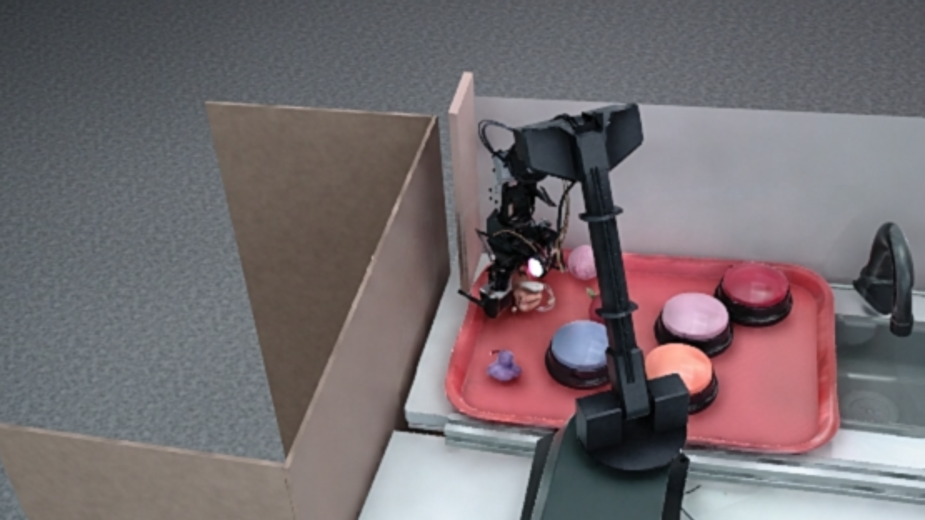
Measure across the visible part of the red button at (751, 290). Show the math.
True size ≈ 8.3 cm
Edge pixels: (734, 266), (776, 324)
Apparent size = sqrt((776 - 734)^2 + (324 - 266)^2) = 72 px
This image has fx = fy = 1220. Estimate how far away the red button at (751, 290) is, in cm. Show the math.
Distance from the camera = focal length * true size / apparent size = 1220 * 8.3 / 72 = 140.6 cm
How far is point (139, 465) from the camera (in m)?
1.106
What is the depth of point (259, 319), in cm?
176.1
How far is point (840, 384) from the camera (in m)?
1.420
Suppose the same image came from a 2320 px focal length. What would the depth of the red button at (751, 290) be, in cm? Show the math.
Distance from the camera = focal length * true size / apparent size = 2320 * 8.3 / 72 = 267.4 cm
